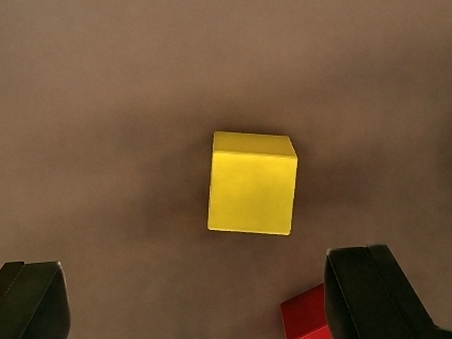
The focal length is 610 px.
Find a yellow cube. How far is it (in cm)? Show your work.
Position in the image: (255, 202)
Edge pixels: (210, 180), (295, 186)
Size in the image = √((295 − 210)² + (186 − 180)²) = 85 px
Physical size ≈ 4.9 cm
Depth = focal length × physical size ÷ size in the image = 610 × 4.9 ÷ 85 = 35.2 cm
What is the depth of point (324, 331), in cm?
37.4
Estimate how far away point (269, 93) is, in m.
0.390
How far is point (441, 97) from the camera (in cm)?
39.0
